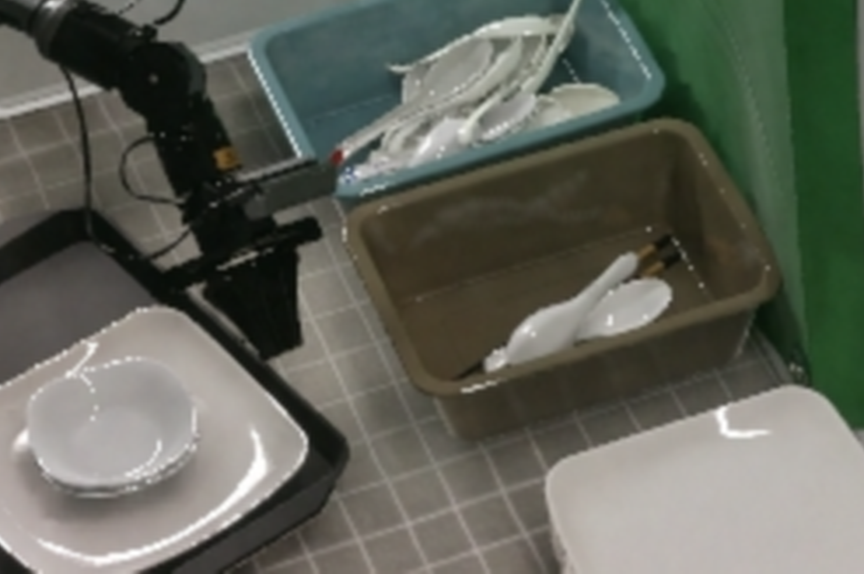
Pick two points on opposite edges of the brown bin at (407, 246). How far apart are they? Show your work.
Physical span ≈ 30.1 cm
Edges: (388, 333), (755, 219)
Span in the image = √((755 − 388)² + (333 − 219)²) = 384 px
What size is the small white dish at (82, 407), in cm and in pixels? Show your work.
Physical span ≈ 12.6 cm
Edges: (32, 445), (195, 404)
Span in the image = √((195 − 32)² + (445 − 404)²) = 168 px
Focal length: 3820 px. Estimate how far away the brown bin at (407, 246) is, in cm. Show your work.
Distance = focal length × physical span ÷ span in the image = 3820 × 30.1 ÷ 384 = 299.4 cm
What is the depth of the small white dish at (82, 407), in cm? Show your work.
Distance = focal length × physical span ÷ span in the image = 3820 × 12.6 ÷ 168 = 286.5 cm
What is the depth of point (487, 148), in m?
3.049
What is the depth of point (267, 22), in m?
3.280
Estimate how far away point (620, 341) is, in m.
2.877
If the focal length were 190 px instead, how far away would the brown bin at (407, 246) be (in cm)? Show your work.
Distance = focal length × physical span ÷ span in the image = 190 × 30.1 ÷ 384 = 14.9 cm
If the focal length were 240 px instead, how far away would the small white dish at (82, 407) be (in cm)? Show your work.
Distance = focal length × physical span ÷ span in the image = 240 × 12.6 ÷ 168 = 18.0 cm
